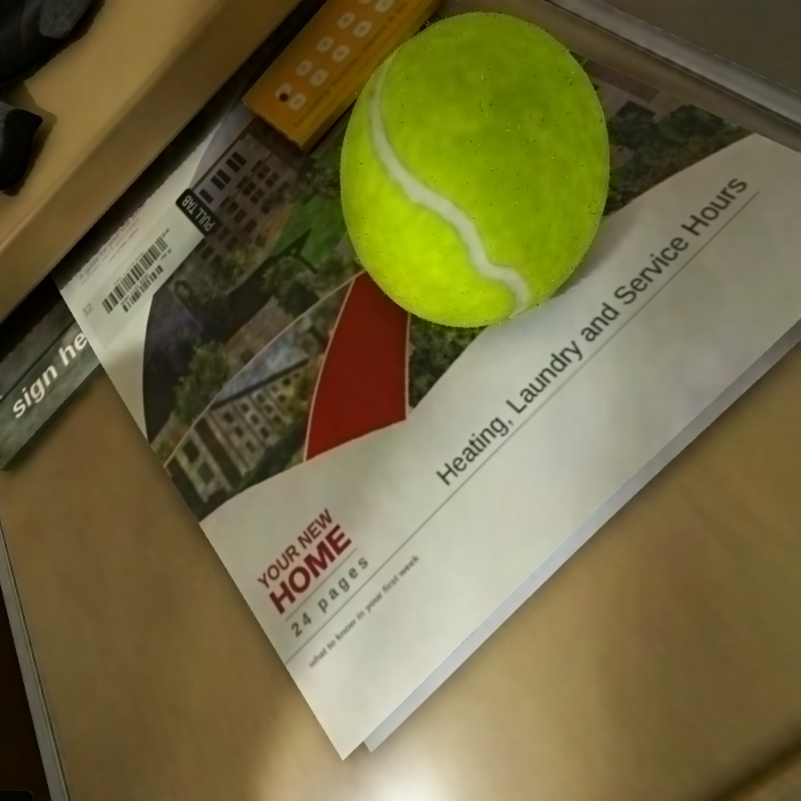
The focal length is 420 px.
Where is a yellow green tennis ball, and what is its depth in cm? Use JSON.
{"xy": [482, 168], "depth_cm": 7.9}
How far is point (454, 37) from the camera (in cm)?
7.9
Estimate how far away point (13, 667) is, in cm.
27.9
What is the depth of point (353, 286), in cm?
15.7
